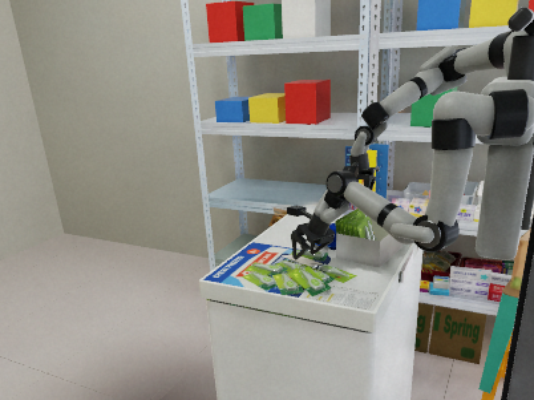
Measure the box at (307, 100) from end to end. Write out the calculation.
True size ≈ 19.8 cm
Edge pixels: (307, 79), (307, 123)
Size in the image = 123 - 79 = 44 px
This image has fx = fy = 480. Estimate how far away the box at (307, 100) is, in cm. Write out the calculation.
Distance = focal length × true size / size in the image = 480 × 19.8 / 44 = 216.0 cm
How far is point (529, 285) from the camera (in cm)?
120.2
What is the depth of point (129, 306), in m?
2.98
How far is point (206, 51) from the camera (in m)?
2.39
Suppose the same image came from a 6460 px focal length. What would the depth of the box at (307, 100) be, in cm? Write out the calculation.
Distance = focal length × true size / size in the image = 6460 × 19.8 / 44 = 2907.0 cm
